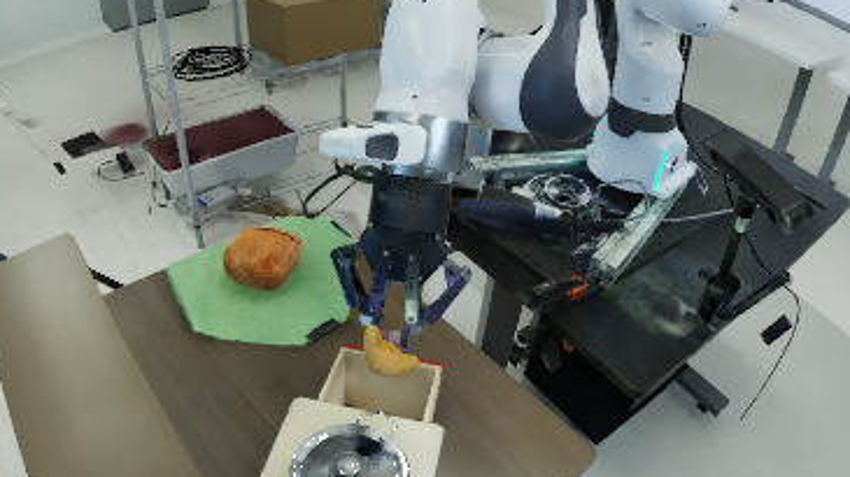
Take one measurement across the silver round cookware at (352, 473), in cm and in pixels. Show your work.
Actual span ≈ 9.7 cm
Edges: (289, 473), (406, 473)
Apparent span = 406 − 289 = 117 px
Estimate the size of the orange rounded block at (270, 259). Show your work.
Actual span ≈ 10.1 cm
Edges: (228, 245), (294, 267)
Apparent span = √((294 − 228)² + (267 − 245)²) = 70 px
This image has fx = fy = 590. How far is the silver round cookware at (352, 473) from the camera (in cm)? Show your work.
Depth = focal length × actual span ÷ apparent span = 590 × 9.7 ÷ 117 = 48.9 cm
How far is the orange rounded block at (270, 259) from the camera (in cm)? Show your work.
Depth = focal length × actual span ÷ apparent span = 590 × 10.1 ÷ 70 = 85.1 cm
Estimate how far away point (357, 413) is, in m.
0.554
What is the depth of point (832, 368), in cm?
158.3
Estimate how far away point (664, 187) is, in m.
0.882
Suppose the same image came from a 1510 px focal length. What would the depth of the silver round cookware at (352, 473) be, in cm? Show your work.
Depth = focal length × actual span ÷ apparent span = 1510 × 9.7 ÷ 117 = 125.2 cm
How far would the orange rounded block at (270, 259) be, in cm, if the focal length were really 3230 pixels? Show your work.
Depth = focal length × actual span ÷ apparent span = 3230 × 10.1 ÷ 70 = 466.0 cm
